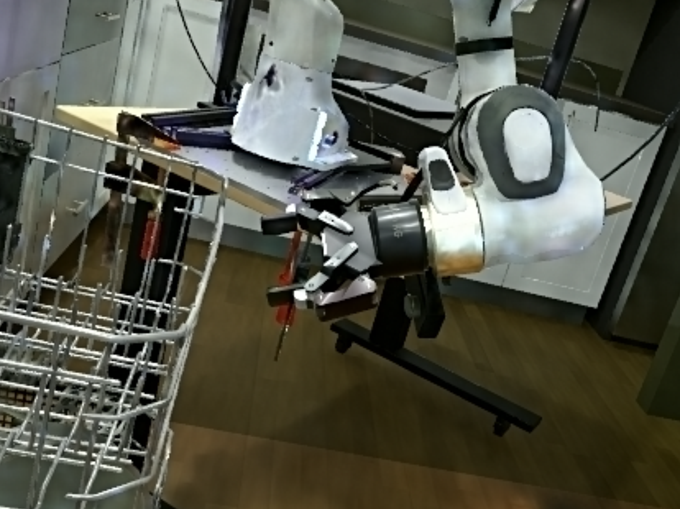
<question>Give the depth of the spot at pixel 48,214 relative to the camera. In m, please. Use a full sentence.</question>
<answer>Along the camera's viewing axis, the spot at pixel 48,214 is 2.04 m out.</answer>
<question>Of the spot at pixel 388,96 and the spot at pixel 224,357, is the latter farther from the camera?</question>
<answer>Yes</answer>
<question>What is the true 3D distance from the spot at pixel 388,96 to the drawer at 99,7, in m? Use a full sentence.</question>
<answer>The spot at pixel 388,96 and the drawer at 99,7 are 0.84 m apart.</answer>
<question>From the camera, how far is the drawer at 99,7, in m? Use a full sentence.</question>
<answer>The drawer at 99,7 appears at a camera distance of 2.06 m.</answer>
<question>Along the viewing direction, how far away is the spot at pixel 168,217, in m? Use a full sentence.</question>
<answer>From the viewpoint of this photo, the spot at pixel 168,217 is 1.25 m away.</answer>
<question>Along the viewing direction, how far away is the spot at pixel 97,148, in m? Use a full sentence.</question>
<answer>The spot at pixel 97,148 is at a depth of 2.43 m.</answer>
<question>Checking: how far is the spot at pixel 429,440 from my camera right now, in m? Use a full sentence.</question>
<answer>The spot at pixel 429,440 has a depth from the camera of 2.03 m.</answer>
